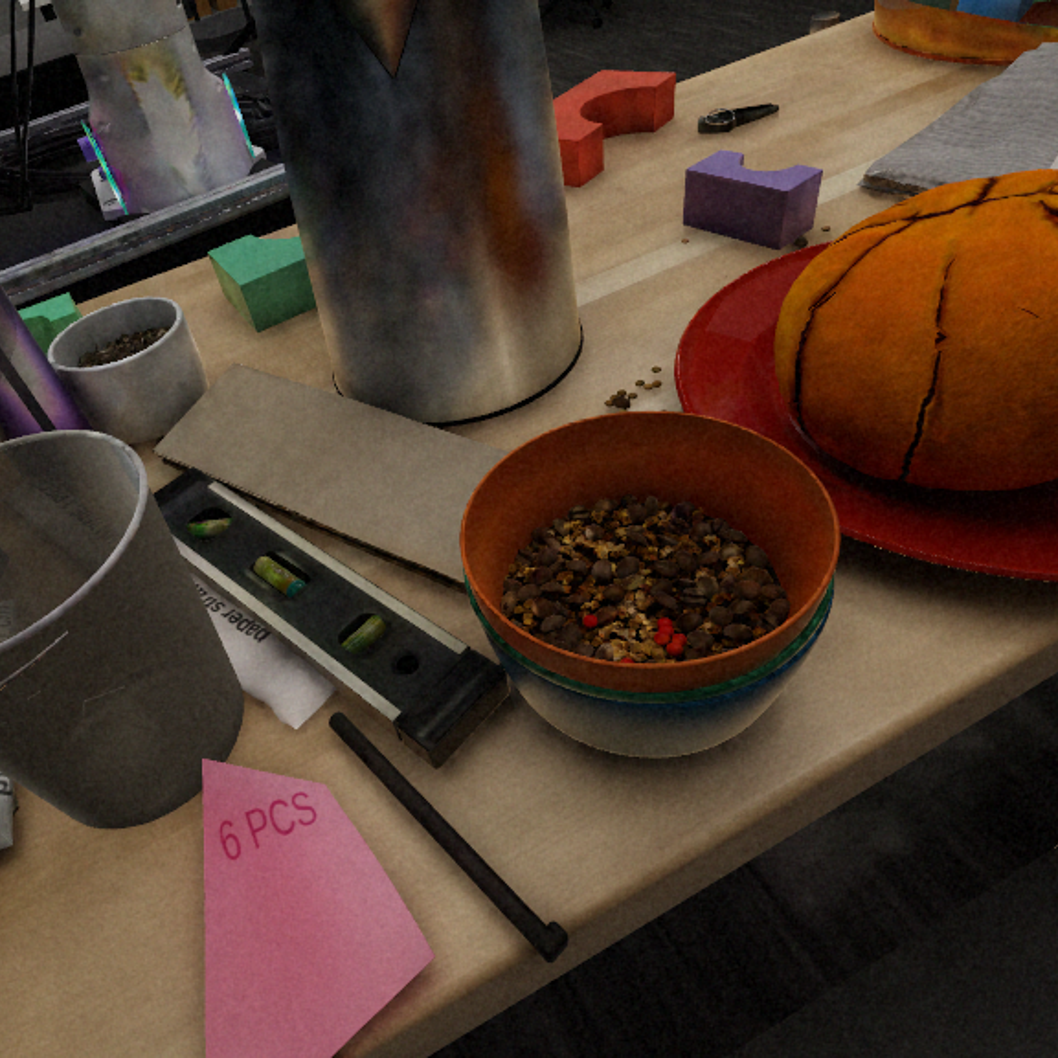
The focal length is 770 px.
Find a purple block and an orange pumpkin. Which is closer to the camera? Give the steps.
Purple block: at (748, 195), depth ≈ 48.5 cm
Orange pumpkin: at (1009, 305), depth ≈ 25.4 cm
Compare the depths: 25.4 < 48.5
Answer: orange pumpkin
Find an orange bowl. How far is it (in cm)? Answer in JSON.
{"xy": [601, 581], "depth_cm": 28.1}
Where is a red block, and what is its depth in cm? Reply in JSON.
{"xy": [583, 109], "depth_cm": 64.0}
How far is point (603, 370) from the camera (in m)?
0.433
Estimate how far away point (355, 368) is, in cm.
41.9
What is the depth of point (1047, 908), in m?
1.045
